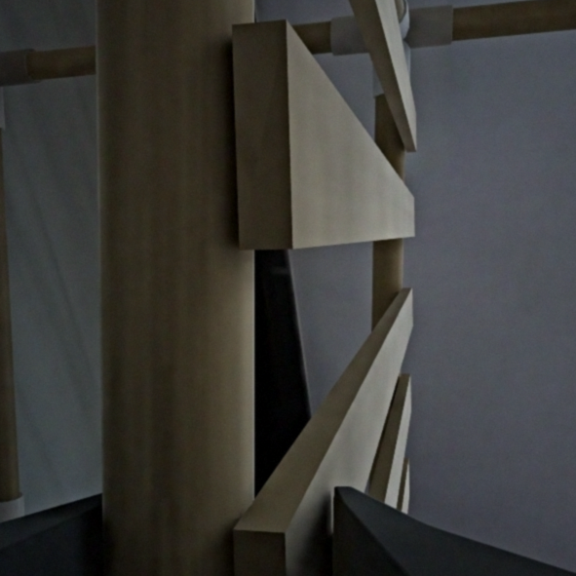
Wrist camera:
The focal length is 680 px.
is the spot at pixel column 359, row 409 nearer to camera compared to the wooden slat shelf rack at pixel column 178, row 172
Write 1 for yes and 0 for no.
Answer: 0
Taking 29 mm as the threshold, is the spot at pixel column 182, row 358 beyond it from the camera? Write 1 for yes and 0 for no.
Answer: 1
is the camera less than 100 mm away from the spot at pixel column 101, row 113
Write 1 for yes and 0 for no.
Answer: 1
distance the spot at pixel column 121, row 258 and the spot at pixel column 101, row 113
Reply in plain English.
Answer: ~16 mm
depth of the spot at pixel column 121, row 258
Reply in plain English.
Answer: Around 71 mm.
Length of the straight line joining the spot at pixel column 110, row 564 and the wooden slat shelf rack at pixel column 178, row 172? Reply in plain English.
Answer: Roughly 43 mm in a straight line.
